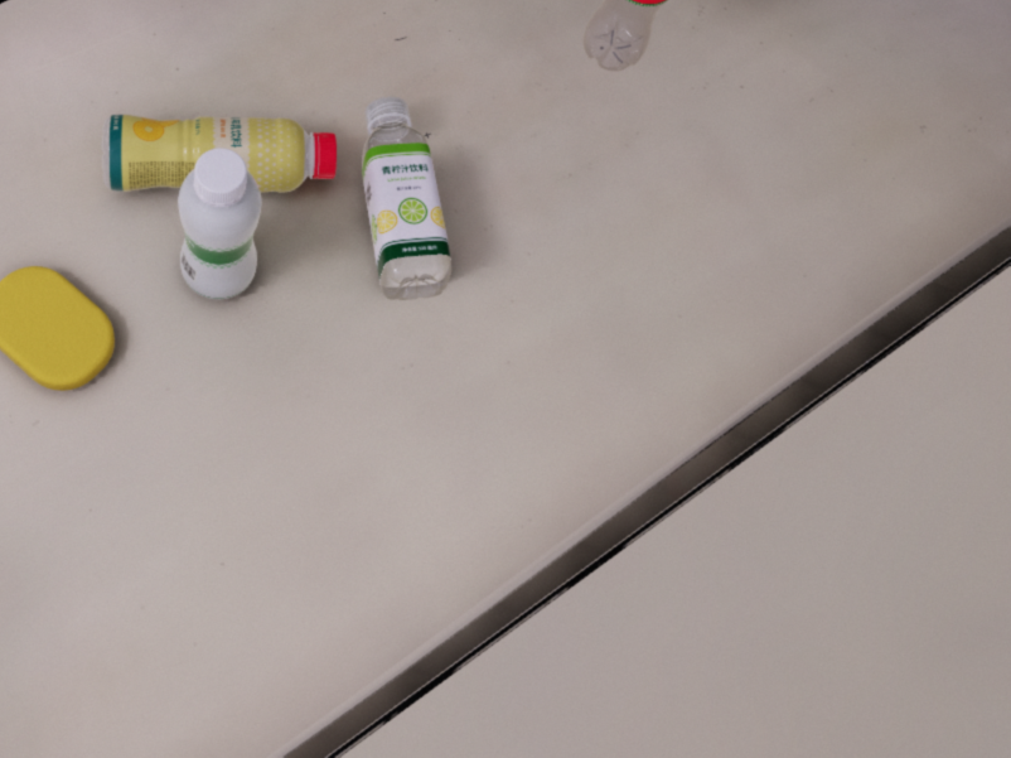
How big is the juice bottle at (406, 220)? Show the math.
Actual span ≈ 16.6 cm
Endpoints: (388, 112), (419, 297)
Span in pixels = √((419 - 388)² + (297 - 112)²) = 188 px
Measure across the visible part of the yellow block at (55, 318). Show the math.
Actual span ≈ 7.9 cm
Endpoints: (15, 364), (80, 291)
Span in pixels = √((80 - 15)² + (364 - 291)²) = 98 px
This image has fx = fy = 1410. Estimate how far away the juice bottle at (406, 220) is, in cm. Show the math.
Distance = focal length × actual span / span in pixels = 1410 × 16.6 / 188 = 124.5 cm
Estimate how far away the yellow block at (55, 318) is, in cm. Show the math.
Distance = focal length × actual span / span in pixels = 1410 × 7.9 / 98 = 113.7 cm
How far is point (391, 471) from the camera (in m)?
1.139
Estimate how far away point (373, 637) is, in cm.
108.1
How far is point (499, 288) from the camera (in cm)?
121.8
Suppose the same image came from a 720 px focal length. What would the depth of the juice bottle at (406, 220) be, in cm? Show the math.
Distance = focal length × actual span / span in pixels = 720 × 16.6 / 188 = 63.6 cm
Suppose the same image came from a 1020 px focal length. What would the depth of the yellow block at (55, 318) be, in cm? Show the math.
Distance = focal length × actual span / span in pixels = 1020 × 7.9 / 98 = 82.2 cm
